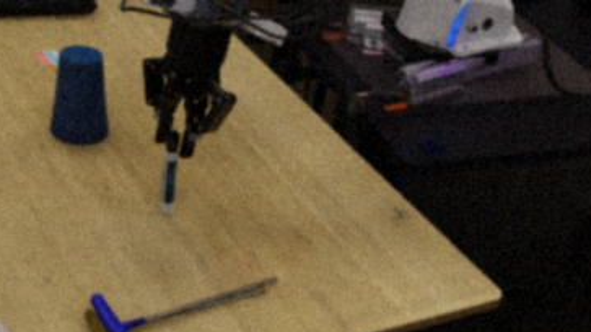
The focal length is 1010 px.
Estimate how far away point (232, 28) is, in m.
1.234
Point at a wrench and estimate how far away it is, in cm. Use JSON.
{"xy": [90, 318], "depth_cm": 115.5}
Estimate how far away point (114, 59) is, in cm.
169.4
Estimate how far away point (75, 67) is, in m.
1.402
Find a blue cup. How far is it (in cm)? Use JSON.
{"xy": [74, 93], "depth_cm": 142.3}
